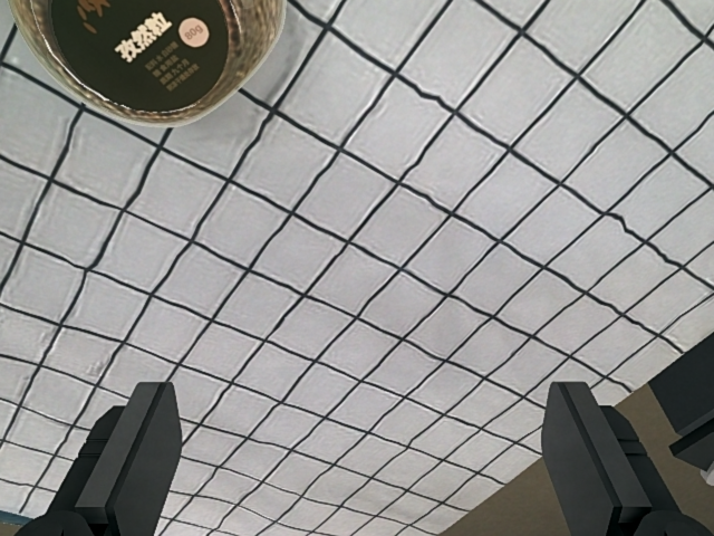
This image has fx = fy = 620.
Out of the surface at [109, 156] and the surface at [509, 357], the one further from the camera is the surface at [509, 357].
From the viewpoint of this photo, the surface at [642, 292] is 40 cm away.
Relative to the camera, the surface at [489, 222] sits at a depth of 35 cm.
